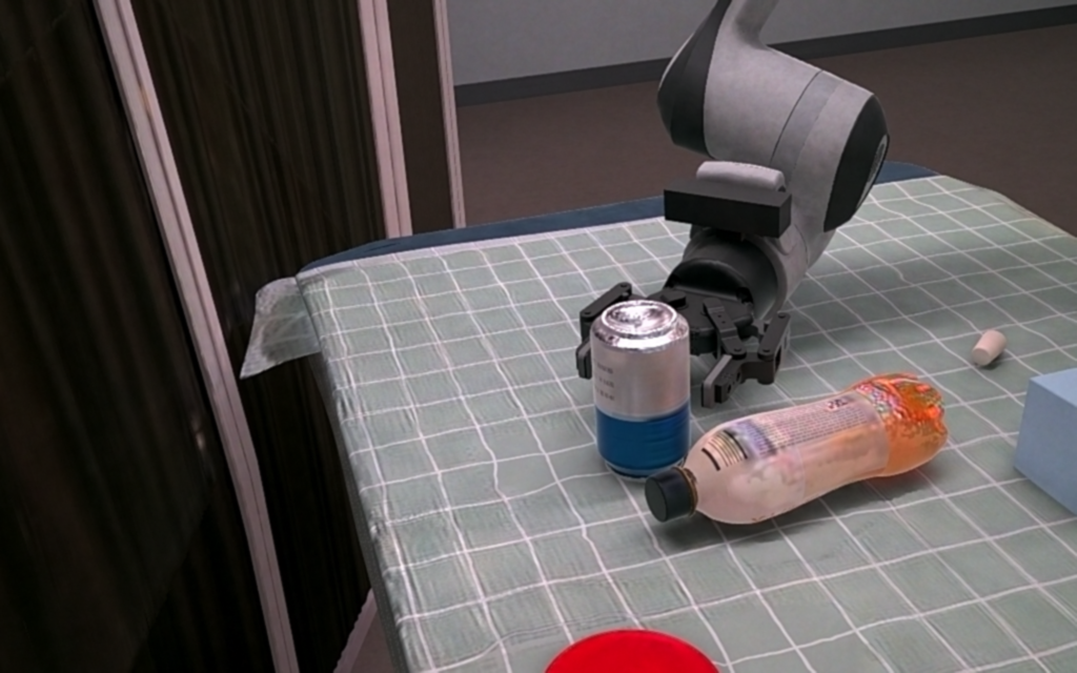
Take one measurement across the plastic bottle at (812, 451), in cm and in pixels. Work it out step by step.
Real size ≈ 5.8 cm
Endpoints: (797, 406), (826, 493)
Size in the image = √((826 − 797)² + (493 − 406)²) = 92 px
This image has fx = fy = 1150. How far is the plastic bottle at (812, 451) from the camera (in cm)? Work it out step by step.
Depth = focal length × real size / size in the image = 1150 × 5.8 / 92 = 72.5 cm
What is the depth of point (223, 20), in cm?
111.0
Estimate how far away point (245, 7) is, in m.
1.149
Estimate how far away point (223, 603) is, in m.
1.141
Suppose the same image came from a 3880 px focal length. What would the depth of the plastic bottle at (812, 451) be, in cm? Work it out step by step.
Depth = focal length × real size / size in the image = 3880 × 5.8 / 92 = 244.6 cm
